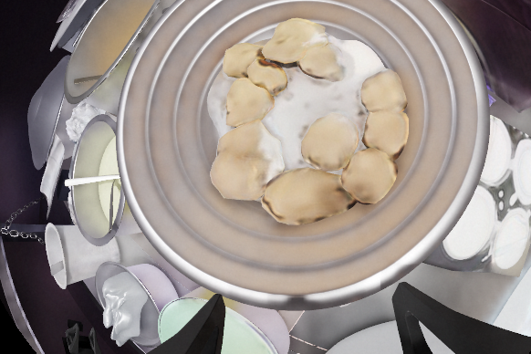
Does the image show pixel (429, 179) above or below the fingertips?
Above

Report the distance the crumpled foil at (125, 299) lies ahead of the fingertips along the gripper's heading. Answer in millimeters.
129

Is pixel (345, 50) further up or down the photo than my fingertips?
Up

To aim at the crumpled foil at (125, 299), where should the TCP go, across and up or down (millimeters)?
left: 325, down: 273

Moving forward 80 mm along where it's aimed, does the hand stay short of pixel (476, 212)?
Yes

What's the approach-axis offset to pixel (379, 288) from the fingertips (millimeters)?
23

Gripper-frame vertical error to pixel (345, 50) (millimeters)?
up: 140

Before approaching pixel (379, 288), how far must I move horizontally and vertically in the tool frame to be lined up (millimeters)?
right: 48, down: 27

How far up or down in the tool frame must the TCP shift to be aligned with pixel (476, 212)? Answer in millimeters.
down: 81

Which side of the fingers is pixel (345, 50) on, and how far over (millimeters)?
right: 64

